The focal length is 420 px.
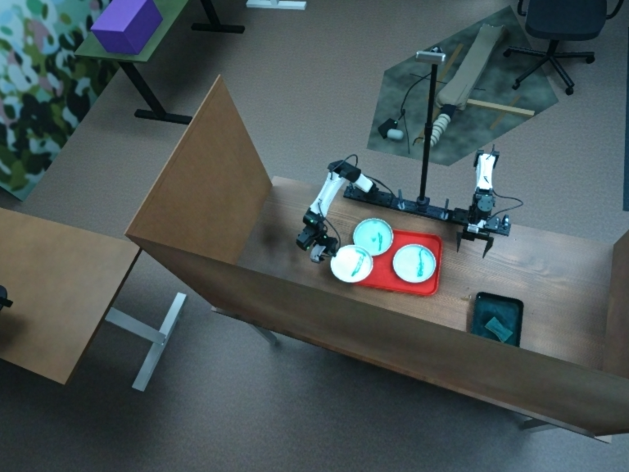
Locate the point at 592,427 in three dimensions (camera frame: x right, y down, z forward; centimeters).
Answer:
(94.8, 65.2, 141.6)

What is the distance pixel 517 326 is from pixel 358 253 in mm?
713

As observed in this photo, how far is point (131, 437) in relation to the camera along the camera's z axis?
2.498m

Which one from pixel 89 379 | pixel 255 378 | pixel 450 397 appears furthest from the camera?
pixel 89 379

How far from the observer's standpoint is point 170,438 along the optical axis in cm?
245.2

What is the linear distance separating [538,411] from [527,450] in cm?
80.2

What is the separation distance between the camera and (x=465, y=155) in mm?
2991

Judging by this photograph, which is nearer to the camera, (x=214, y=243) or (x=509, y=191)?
(x=214, y=243)

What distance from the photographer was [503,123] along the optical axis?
3.060m

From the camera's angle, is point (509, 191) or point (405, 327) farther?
point (509, 191)

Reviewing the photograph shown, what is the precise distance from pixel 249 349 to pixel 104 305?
2.985ft

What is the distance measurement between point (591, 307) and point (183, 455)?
222.9cm

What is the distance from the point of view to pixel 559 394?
1195 millimetres

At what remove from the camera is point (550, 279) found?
1.752m

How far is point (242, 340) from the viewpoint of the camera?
2.653m

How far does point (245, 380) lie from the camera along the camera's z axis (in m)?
2.531

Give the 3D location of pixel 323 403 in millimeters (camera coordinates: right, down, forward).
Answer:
(54, 963, 2388)
